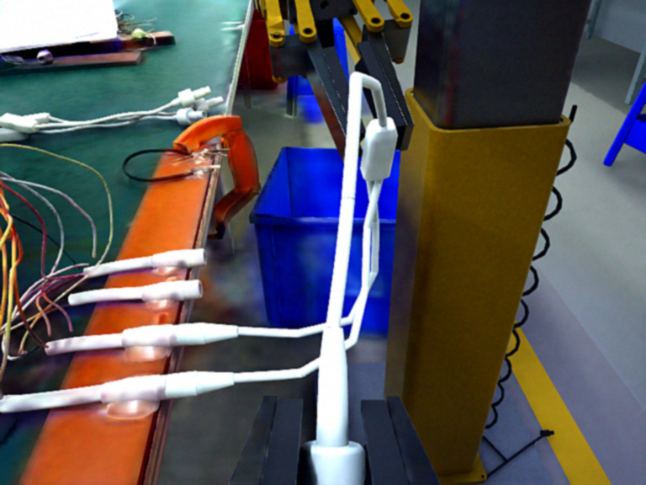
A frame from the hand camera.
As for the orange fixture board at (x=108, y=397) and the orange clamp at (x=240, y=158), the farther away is the orange clamp.
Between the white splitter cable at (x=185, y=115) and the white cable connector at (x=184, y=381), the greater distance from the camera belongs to the white splitter cable.
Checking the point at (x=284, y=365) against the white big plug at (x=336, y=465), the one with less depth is the white big plug at (x=336, y=465).
